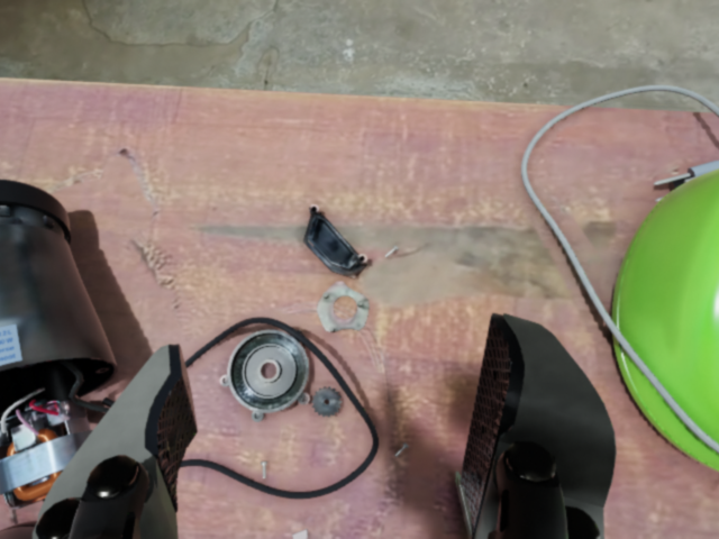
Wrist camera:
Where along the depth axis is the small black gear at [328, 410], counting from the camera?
0.33 m
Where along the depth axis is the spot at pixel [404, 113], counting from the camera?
0.39 m
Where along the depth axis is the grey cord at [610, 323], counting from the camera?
0.31 m
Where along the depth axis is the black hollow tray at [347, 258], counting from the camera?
0.36 m
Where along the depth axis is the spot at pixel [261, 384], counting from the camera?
0.34 m
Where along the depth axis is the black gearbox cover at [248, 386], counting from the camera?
0.33 m
